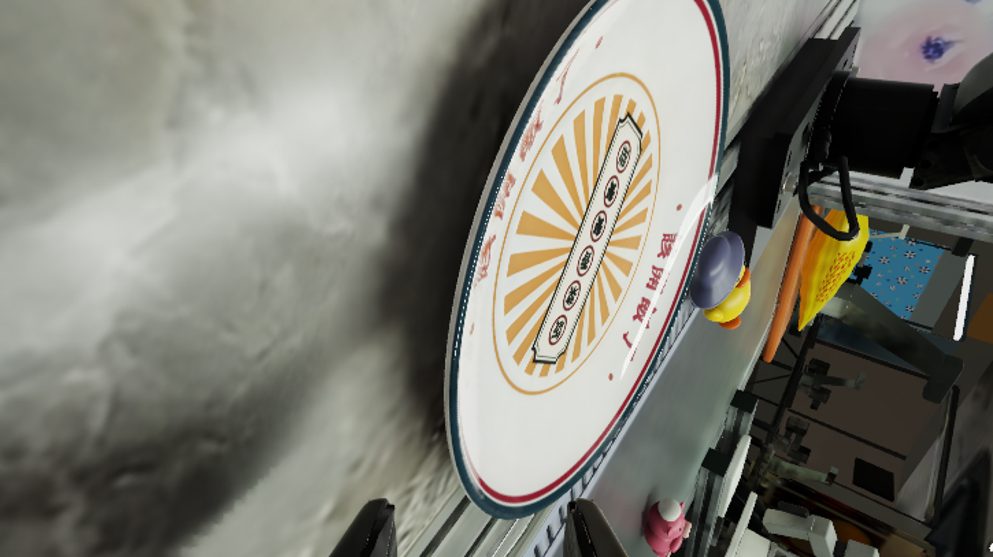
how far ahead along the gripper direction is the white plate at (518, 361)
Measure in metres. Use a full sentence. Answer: The approach depth from the fingertips to the white plate at (518, 361) is about 0.069 metres.
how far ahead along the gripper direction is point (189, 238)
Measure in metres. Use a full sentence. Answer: The approach depth from the fingertips to point (189, 238) is about 0.009 metres.
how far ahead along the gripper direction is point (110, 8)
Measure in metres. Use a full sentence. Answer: The approach depth from the fingertips to point (110, 8) is about 0.007 metres.
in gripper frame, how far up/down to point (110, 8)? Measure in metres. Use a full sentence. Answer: The TCP, moving up or down in the tool frame to center on point (110, 8), needs to go 0.084 metres up.
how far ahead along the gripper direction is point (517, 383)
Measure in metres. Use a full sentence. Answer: The approach depth from the fingertips to point (517, 383) is about 0.068 metres.
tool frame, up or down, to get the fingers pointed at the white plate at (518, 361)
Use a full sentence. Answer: In gripper coordinates, pointing straight at the white plate at (518, 361) requires the gripper to move down.
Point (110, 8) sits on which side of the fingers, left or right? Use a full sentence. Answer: The side of the gripper that point (110, 8) is on is the left.
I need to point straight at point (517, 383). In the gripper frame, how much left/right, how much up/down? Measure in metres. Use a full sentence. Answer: Aligning the claw with point (517, 383) in gripper coordinates takes 0.008 metres to the right and 0.025 metres down.
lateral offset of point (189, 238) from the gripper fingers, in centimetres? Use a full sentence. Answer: The sideways correction needed to align the end effector with point (189, 238) is 4.3 centimetres to the left.
